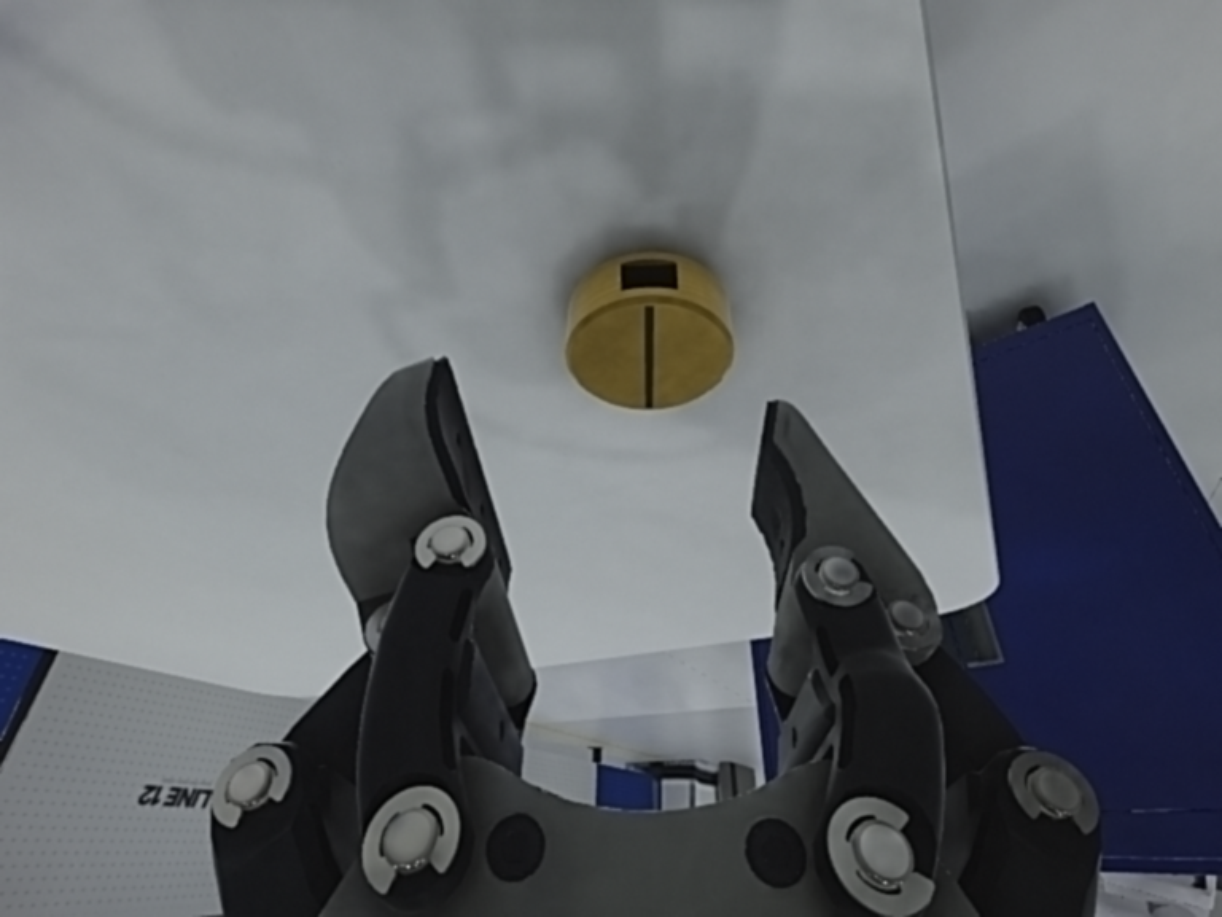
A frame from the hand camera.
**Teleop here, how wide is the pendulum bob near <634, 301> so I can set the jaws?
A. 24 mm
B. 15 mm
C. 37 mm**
C.

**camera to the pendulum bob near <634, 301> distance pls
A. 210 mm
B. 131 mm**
B.

